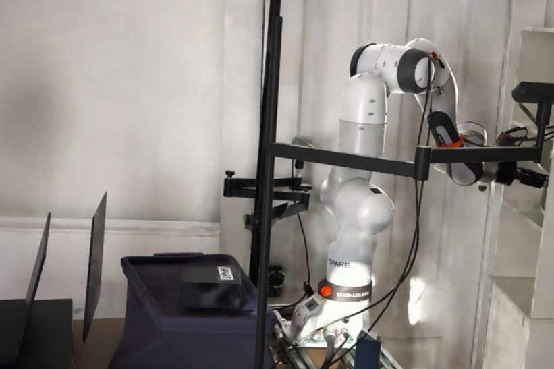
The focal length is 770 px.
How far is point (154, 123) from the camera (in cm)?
239.3
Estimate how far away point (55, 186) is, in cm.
240.7
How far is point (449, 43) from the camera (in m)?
2.42
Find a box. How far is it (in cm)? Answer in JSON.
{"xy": [211, 278], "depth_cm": 167.0}
